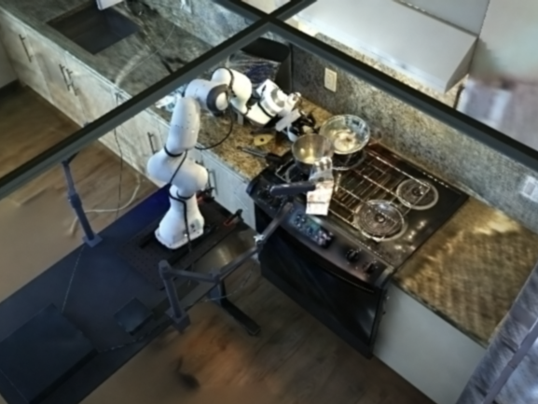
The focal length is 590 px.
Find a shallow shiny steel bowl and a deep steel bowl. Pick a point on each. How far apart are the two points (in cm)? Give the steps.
Shallow shiny steel bowl: pixel (352, 132), depth ≈ 287.1 cm
Deep steel bowl: pixel (315, 144), depth ≈ 277.7 cm
Gap in the image plane ≈ 20.2 cm
Depth gap = 287.1 - 277.7 = 9.4 cm
Distance = √(gap in the image plane² + depth gap²) = √(20.2² + 9.4²) = 22.3 cm
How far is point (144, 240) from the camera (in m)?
2.590
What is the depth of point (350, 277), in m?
2.624
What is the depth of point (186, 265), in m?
2.523
